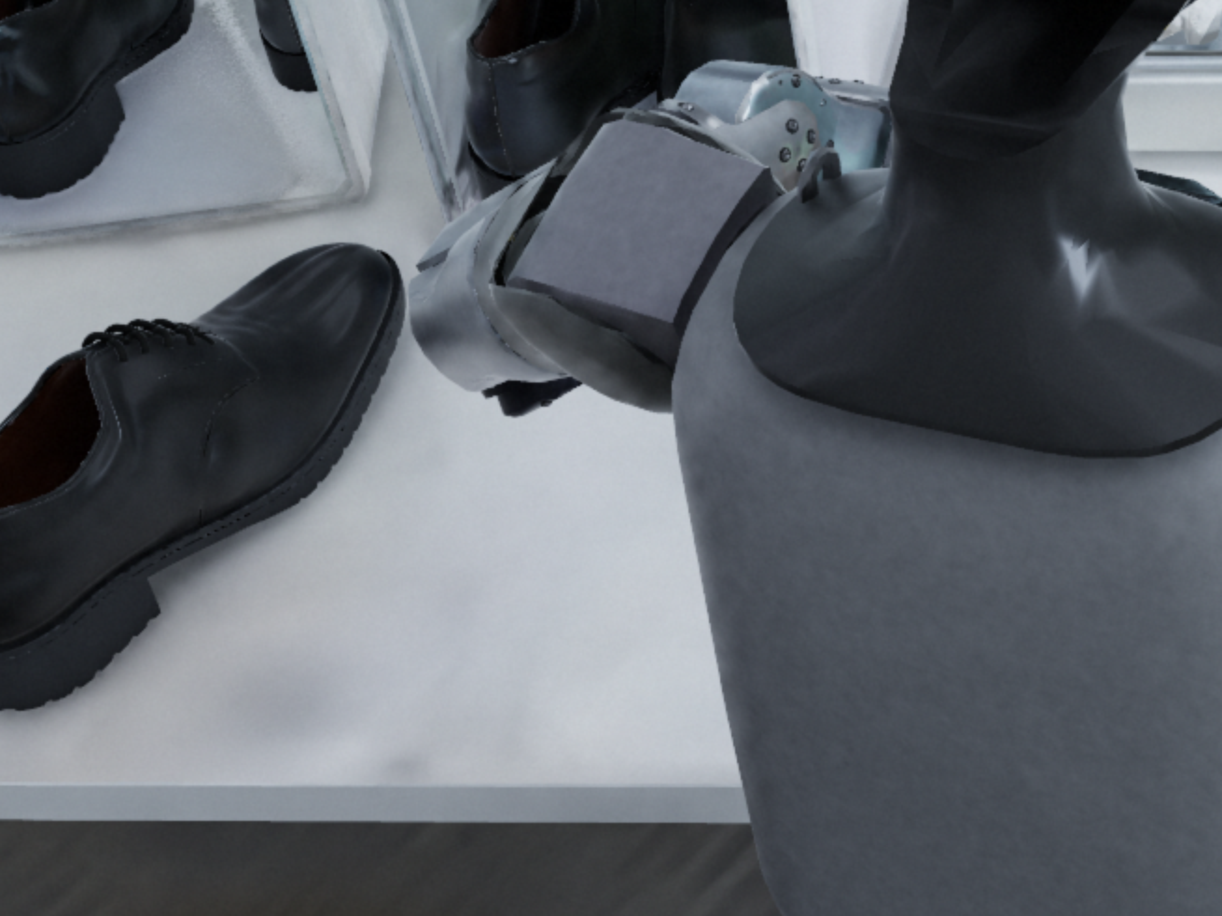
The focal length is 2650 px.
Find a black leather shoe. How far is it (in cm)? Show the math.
Position in the image: (170, 482)
Opposite edges: (76, 350), (232, 535)
Apparent size = sqrt((232 - 76)^2 + (535 - 350)^2) = 242 px
Actual size: about 11.4 cm
Distance from the camera = focal length * actual size / apparent size = 2650 * 11.4 / 242 = 124.8 cm
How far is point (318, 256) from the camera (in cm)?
130.6
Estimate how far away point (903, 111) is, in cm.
66.8
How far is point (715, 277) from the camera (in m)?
0.747
